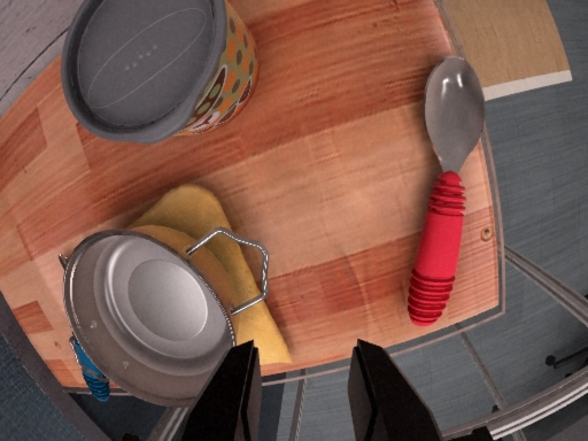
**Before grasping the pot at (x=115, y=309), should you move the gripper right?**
No.

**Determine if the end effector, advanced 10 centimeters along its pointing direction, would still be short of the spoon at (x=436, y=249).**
No.

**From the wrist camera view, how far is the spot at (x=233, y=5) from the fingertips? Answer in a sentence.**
The separation between the fingertips and the spot at (x=233, y=5) measures 16.5 centimeters.

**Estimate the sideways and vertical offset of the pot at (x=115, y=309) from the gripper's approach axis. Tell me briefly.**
Move the gripper 11.6 centimeters left and 2.2 centimeters down.

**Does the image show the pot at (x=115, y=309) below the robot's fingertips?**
No.

